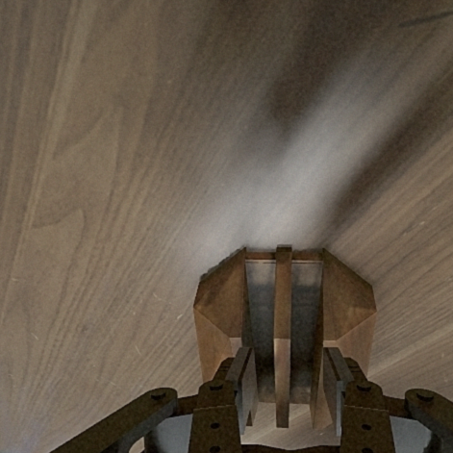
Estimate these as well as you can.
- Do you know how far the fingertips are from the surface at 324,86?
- 0.133 metres
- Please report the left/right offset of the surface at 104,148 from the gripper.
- left 0.099 metres
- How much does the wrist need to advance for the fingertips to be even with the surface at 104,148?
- 0.030 metres
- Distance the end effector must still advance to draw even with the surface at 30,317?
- 0.101 metres
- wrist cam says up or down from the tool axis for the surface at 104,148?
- up
